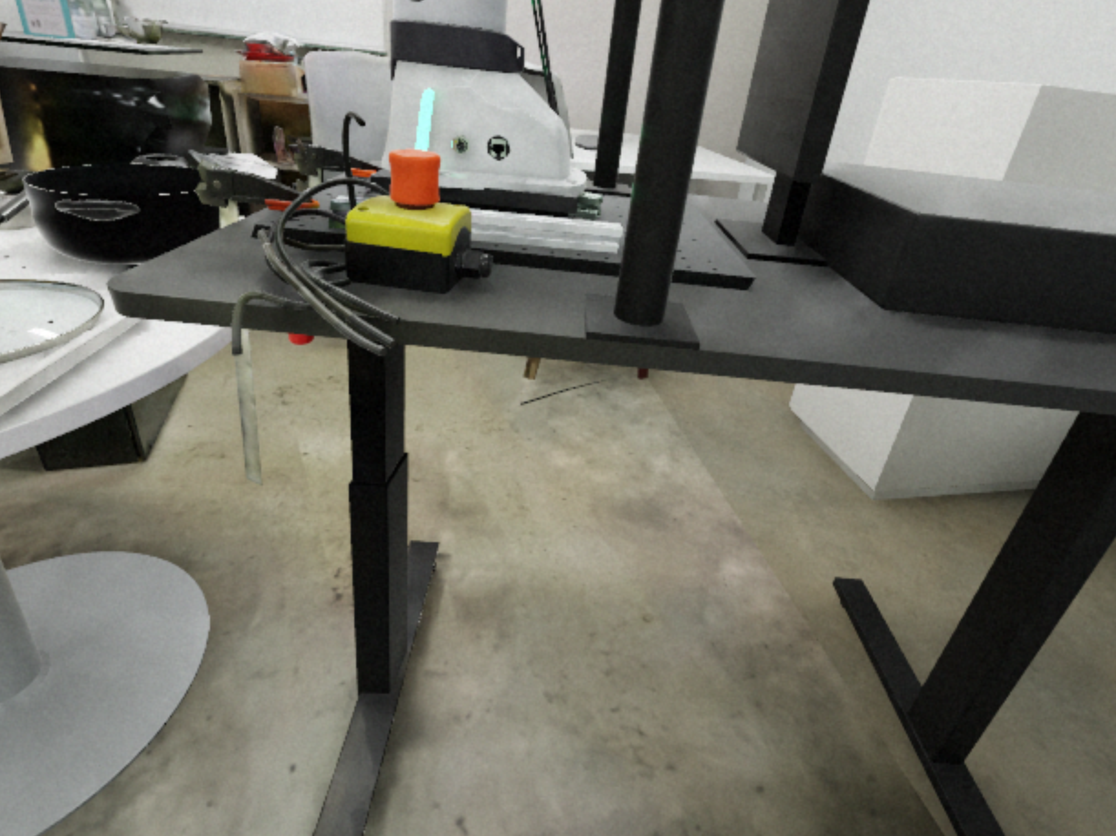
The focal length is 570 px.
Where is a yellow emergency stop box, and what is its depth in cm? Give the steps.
Pixel: (386, 245)
Opposite edges: (345, 236), (489, 254)
Apparent span = sqrt((489 - 345)^2 + (254 - 236)^2) = 145 px
Real span: about 10.8 cm
Depth = focal length * real span / apparent span = 570 * 10.8 / 145 = 42.5 cm
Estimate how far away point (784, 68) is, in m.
0.629
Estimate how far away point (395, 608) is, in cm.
92.0
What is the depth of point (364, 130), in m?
2.299
